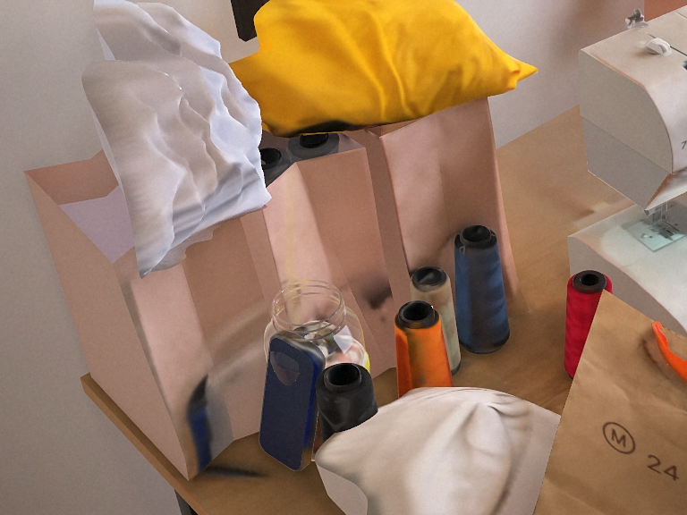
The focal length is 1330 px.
- Judging from the image, how far is the black thread cone @ (335, 391) from the blue thread cone @ (472, 325)?
[a] 0.23m [b] 0.13m
- [a]
- Estimate the camera's range to the orange thread cone @ (424, 341).
[a] 2.58m [b] 1.22m [c] 5.46m
- [b]
- Has the white cloth @ (156, 139) got more than 3m of space between it and the camera?
[a] No [b] Yes
- [a]
